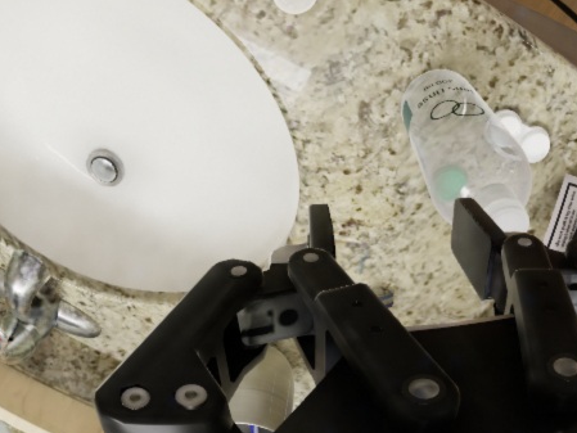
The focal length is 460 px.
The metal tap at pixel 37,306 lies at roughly 18.0 inches from the camera.
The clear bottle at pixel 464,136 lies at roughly 8.8 inches from the camera.
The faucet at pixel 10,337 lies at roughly 16.6 inches from the camera.
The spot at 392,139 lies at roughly 13.8 inches from the camera.
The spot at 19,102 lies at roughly 19.8 inches from the camera.
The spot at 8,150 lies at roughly 20.4 inches from the camera.
